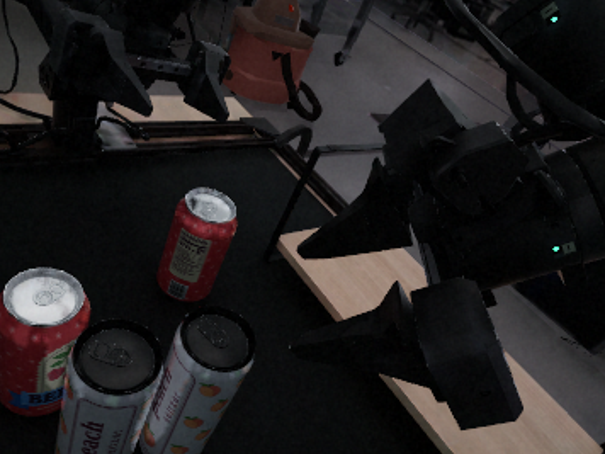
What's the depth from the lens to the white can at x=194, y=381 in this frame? 315 millimetres.
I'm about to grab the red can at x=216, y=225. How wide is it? 62 millimetres.
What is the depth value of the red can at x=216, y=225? 472 millimetres.
